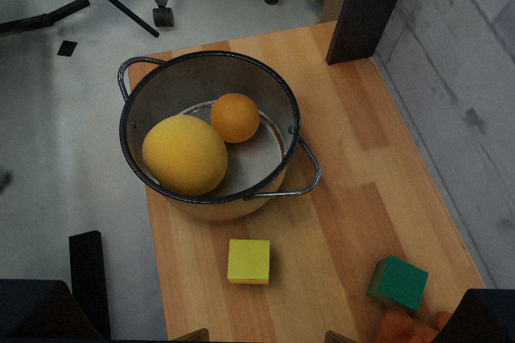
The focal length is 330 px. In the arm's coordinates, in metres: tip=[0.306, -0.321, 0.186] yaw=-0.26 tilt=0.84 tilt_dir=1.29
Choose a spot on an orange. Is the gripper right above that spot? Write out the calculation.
Orange: at (236, 127)
Where the gripper would land: (264, 331)
Offset right in the image ≈ -0.028 m
Offset up in the image ≈ 0.155 m
Image right, in the arm's axes = (cos(yaw), sin(yaw)) = (cos(-0.26), sin(-0.26)) = (0.966, -0.257)
Image up, in the arm's axes = (-sin(yaw), cos(yaw)) = (0.257, 0.966)
Move = offset right × image right + offset up × image up = -0.028 × (0.966, -0.257) + 0.155 × (0.257, 0.966) = (0.013, 0.157) m
Goal = tip + move = (0.306, -0.321) + (0.013, 0.157) = (0.319, -0.164) m
Length of the move = √(0.013² + 0.157²) = 0.158 m
Lined up (within 0.02 m)? 0.158 ≥ 0.02, so no
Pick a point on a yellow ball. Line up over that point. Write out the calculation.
Yellow ball: at (175, 159)
Where the gripper would land: (264, 331)
Offset right in the image ≈ -0.065 m
Offset up in the image ≈ 0.110 m
Image right, in the arm's axes = (cos(yaw), sin(yaw)) = (cos(-0.26), sin(-0.26)) = (0.966, -0.257)
Image up, in the arm's axes = (-sin(yaw), cos(yaw)) = (0.257, 0.966)
Move = offset right × image right + offset up × image up = -0.065 × (0.966, -0.257) + 0.110 × (0.257, 0.966) = (-0.035, 0.123) m
Goal = tip + move = (0.306, -0.321) + (-0.035, 0.123) = (0.271, -0.198) m
Length of the move = √((-0.035)² + 0.123²) = 0.128 m
Lined up to begin with (within 0.02 m)? 0.128 ≥ 0.02, so no
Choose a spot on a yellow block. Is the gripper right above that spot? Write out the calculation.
Yellow block: at (243, 255)
Where the gripper would land: (264, 331)
Offset right in the image ≈ -0.017 m
Offset up in the image ≈ 0.050 m
Image right, in the arm's axes = (cos(yaw), sin(yaw)) = (cos(-0.26), sin(-0.26)) = (0.966, -0.257)
Image up, in the arm's axes = (-sin(yaw), cos(yaw)) = (0.257, 0.966)
Move = offset right × image right + offset up × image up = -0.017 × (0.966, -0.257) + 0.050 × (0.257, 0.966) = (-0.004, 0.053) m
Goal = tip + move = (0.306, -0.321) + (-0.004, 0.053) = (0.302, -0.268) m
Length of the move = √((-0.004)² + 0.053²) = 0.053 m
Lined up (within 0.02 m)? 0.053 ≥ 0.02, so no
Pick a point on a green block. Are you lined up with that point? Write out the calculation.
Green block: at (390, 280)
Where the gripper would land: (264, 331)
Offset right in the image ≈ 0.088 m
Offset up in the image ≈ 0.036 m
Image right, in the arm's axes = (cos(yaw), sin(yaw)) = (cos(-0.26), sin(-0.26)) = (0.966, -0.257)
Image up, in the arm's axes = (-sin(yaw), cos(yaw)) = (0.257, 0.966)
Move = offset right × image right + offset up × image up = 0.088 × (0.966, -0.257) + 0.036 × (0.257, 0.966) = (0.094, 0.012) m
Goal = tip + move = (0.306, -0.321) + (0.094, 0.012) = (0.400, -0.309) m
Length of the move = √(0.094² + 0.012²) = 0.095 m
Lined up (within 0.02 m)? 0.095 ≥ 0.02, so no
